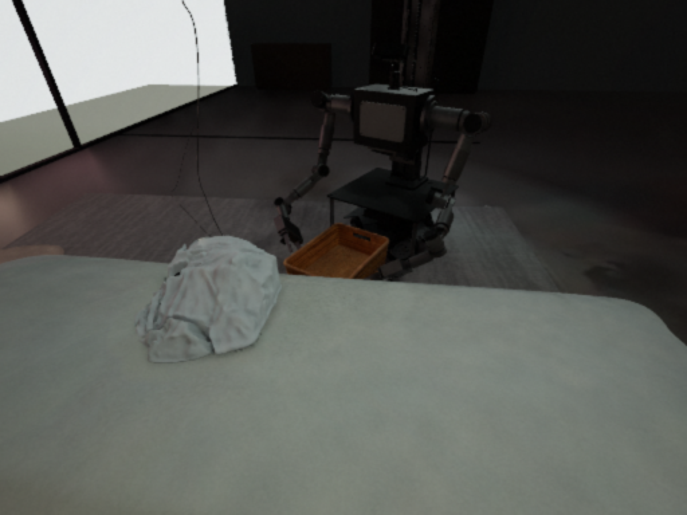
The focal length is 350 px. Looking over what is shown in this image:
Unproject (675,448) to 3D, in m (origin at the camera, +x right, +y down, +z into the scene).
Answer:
(0.533, 0.307, 0.567)

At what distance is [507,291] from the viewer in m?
0.938

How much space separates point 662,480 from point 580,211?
226.0 cm

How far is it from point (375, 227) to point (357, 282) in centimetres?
92.7

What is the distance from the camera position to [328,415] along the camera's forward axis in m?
0.617

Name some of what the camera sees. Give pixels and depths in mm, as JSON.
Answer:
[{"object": "white garment", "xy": [163, 349], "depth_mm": 720}, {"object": "white clothes", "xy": [223, 287], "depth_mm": 785}]

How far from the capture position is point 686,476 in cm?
53.1

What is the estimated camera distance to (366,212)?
6.378 feet

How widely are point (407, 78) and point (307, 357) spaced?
4.677 feet

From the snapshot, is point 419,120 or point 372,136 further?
point 372,136

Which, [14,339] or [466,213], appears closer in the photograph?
[14,339]

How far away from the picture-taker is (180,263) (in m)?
0.894

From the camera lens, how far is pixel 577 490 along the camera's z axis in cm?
51.3

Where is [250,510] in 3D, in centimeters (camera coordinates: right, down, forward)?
(-13.2, 35.7, 49.8)

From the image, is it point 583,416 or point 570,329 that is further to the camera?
point 570,329

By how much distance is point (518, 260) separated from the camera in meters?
1.871

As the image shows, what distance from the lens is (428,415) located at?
2.013 ft

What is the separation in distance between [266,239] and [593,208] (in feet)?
7.219
